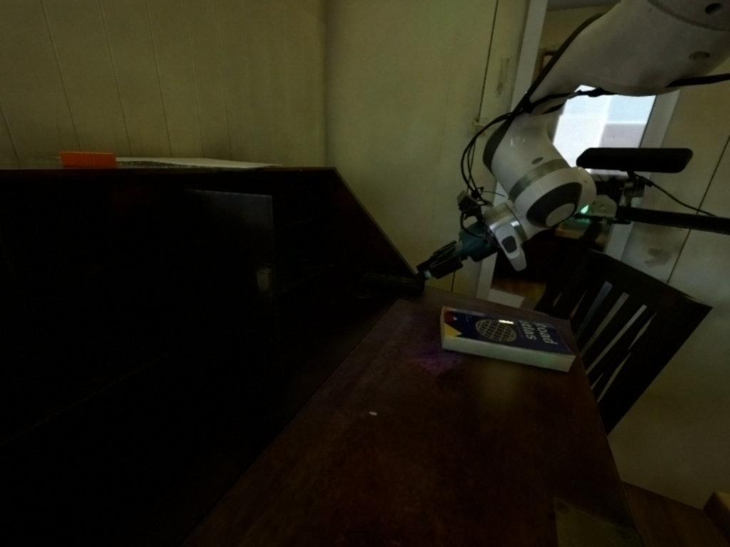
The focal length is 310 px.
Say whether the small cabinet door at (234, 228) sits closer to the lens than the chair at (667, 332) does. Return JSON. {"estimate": true}
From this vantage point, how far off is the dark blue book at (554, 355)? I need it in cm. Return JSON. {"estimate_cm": 46.0}
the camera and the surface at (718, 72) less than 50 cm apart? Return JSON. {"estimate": false}
